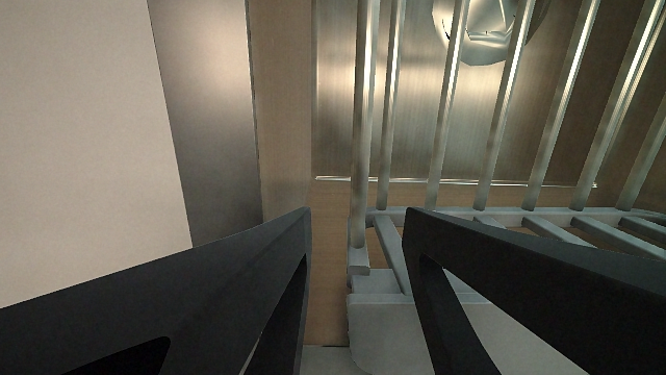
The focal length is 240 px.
Hey, is the metal dish rack at <594, 220> within 10in of your fingertips right now? (Y/N) Y
Along the gripper's forward direction, how far do the fingertips have left to the spot at <278, 108> in inches? Number only. 1.4
how far to the spot at <39, 25> from gripper tips in each direction
Give it in inches. Number only. Use signs: + is right and up and forward. -3.1, +2.1, +0.2
